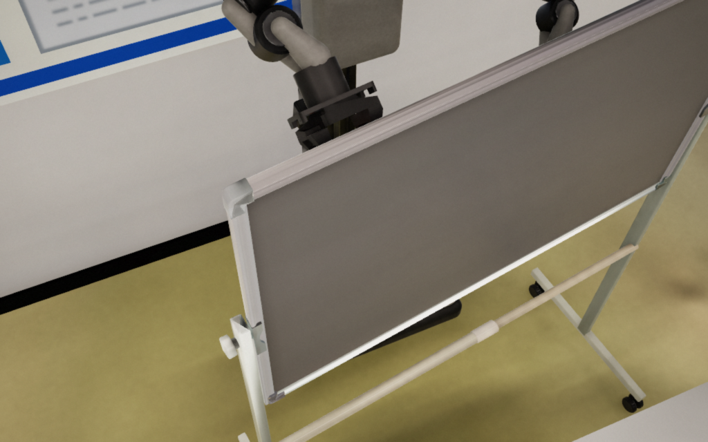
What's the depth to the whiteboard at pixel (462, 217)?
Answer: 119.3 centimetres
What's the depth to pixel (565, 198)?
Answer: 136.3 centimetres
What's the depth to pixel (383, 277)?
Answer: 120.0 centimetres
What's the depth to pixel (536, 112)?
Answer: 106.5 centimetres
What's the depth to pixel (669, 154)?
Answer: 148.2 centimetres
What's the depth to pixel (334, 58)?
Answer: 96.5 centimetres
